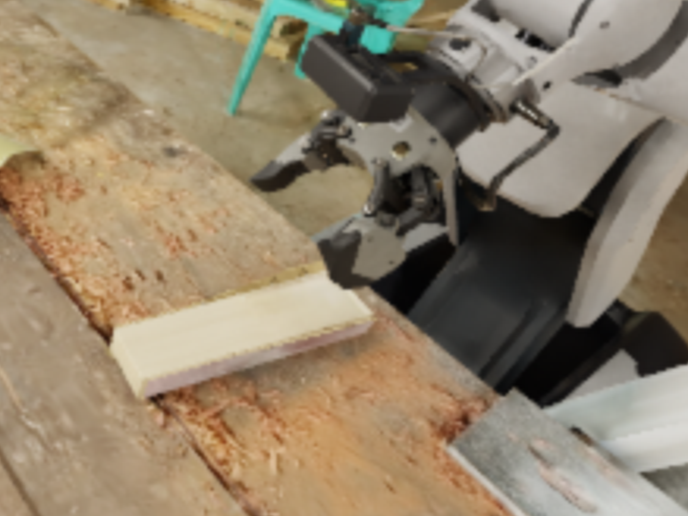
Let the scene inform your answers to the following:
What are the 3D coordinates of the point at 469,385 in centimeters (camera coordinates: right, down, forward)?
(8.3, 9.5, 67.5)

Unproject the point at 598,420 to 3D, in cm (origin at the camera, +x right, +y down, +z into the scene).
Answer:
(17.0, 11.3, 66.9)

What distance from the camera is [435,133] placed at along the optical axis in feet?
1.715

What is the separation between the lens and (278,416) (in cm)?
58.0

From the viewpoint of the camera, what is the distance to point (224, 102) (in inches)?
90.23

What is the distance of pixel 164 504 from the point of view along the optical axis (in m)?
0.495

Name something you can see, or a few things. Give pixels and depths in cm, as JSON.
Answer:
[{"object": "wooden block", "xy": [306, 291], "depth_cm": 65.3}]

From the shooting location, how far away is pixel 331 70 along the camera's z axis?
0.448 m

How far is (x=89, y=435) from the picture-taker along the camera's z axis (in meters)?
0.507

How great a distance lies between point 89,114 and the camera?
78.4 centimetres

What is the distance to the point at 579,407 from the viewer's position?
0.688 meters
